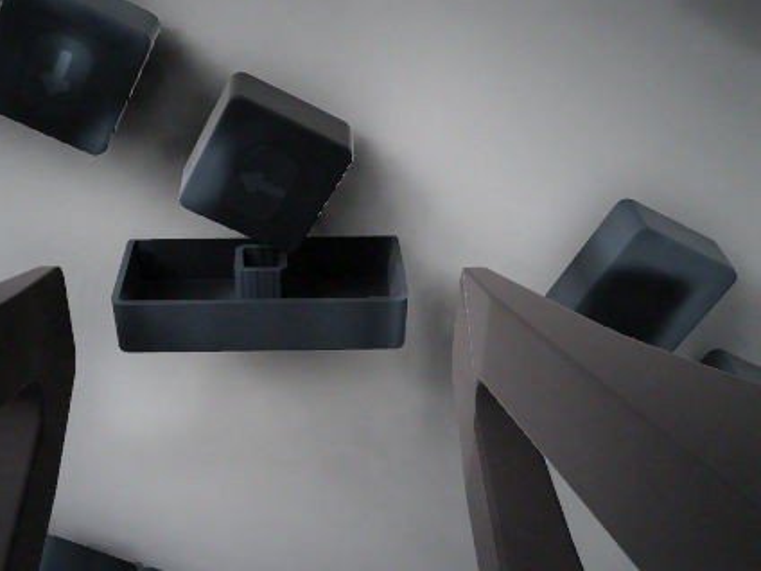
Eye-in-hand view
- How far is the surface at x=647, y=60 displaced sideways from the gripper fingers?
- Right: 45 mm
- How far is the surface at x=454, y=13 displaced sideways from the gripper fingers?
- Right: 22 mm
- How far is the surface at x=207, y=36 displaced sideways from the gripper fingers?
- Left: 6 mm
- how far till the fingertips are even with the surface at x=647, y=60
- About 15 mm
